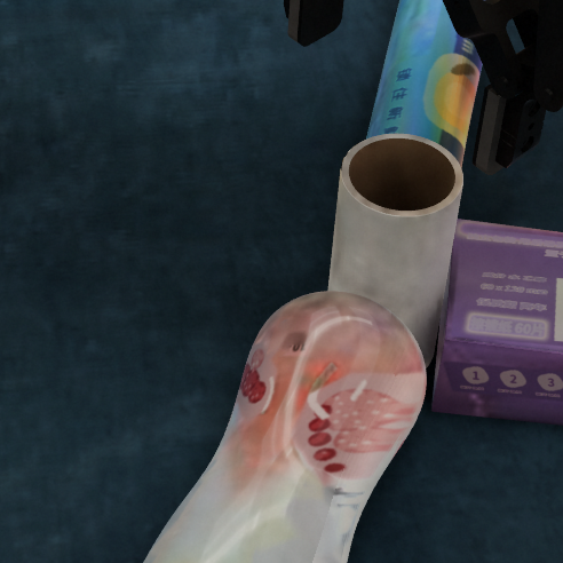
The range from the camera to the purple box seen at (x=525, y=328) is 699 mm.
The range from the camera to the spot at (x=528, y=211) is 808 mm.
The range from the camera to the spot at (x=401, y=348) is 673 mm.
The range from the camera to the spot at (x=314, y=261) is 780 mm.
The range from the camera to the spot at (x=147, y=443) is 707 mm.
